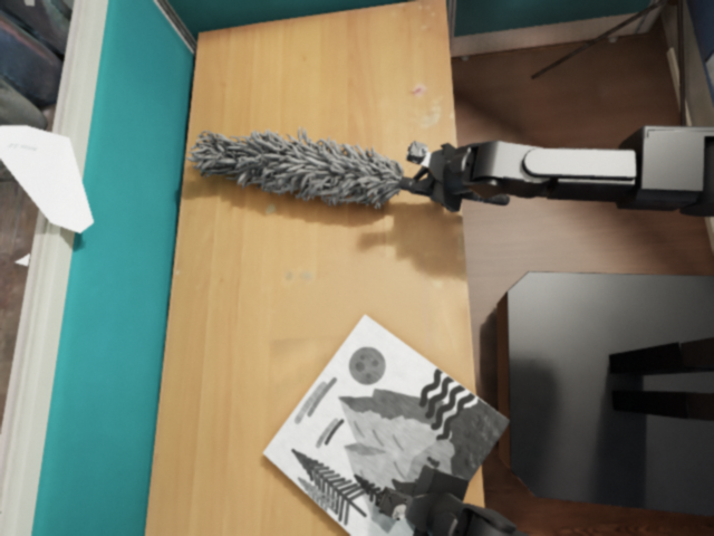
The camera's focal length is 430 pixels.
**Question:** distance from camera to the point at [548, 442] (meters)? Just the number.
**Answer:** 1.149

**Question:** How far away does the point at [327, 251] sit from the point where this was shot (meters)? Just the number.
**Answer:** 0.858

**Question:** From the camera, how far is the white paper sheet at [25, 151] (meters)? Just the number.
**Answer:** 0.590

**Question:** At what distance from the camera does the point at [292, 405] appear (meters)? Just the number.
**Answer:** 0.790

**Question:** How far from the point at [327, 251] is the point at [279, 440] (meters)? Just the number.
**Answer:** 0.356

